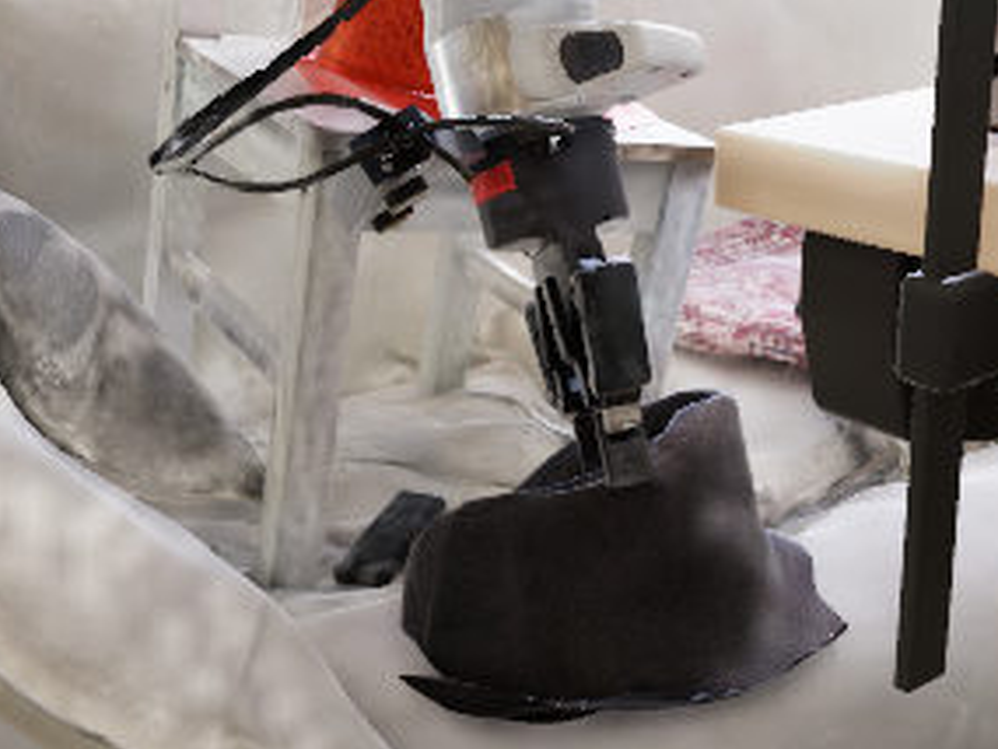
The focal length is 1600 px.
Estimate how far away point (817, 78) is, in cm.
145.5
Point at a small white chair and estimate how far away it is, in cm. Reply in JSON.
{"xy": [295, 358], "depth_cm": 90.1}
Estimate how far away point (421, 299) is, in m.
1.325
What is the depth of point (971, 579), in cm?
87.2
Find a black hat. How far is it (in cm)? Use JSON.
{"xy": [502, 600], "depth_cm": 77.3}
